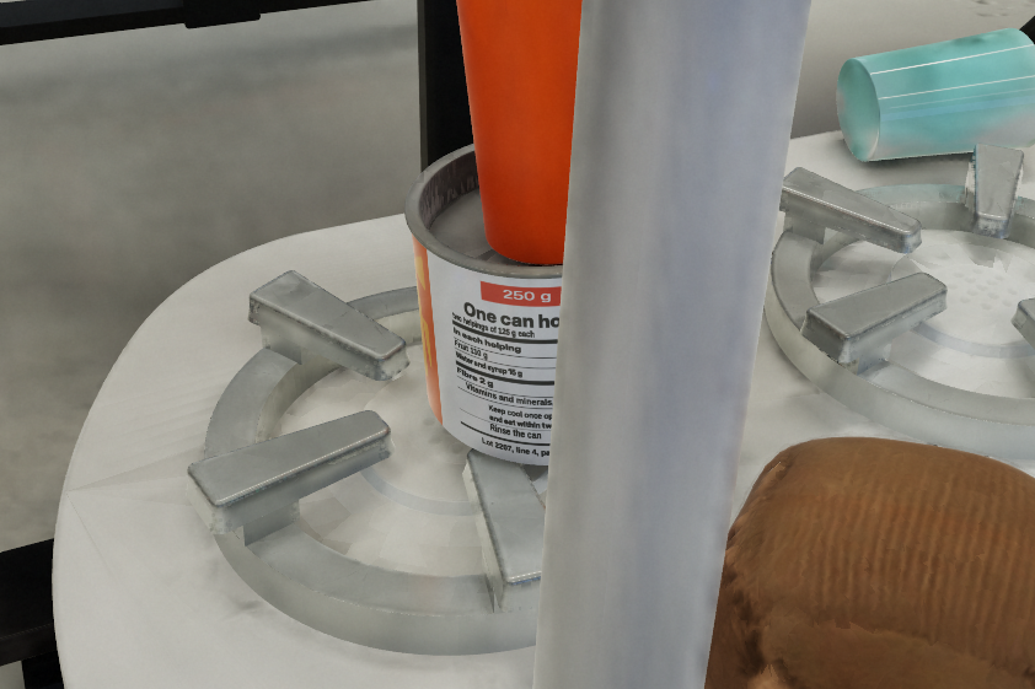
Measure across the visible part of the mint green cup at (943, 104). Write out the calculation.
True size ≈ 4.2 cm
Endpoints: (938, 42), (947, 153)
Size in pixels = sqrt((947 - 938)^2 + (153 - 42)^2) = 111 px
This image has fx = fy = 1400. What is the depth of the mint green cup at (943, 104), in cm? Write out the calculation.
Depth = focal length * true size / size in pixels = 1400 * 4.2 / 111 = 53.0 cm
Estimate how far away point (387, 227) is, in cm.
46.7
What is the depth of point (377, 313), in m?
0.40
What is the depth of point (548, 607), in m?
0.19
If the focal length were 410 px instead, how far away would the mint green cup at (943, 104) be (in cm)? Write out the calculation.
Depth = focal length * true size / size in pixels = 410 * 4.2 / 111 = 15.5 cm
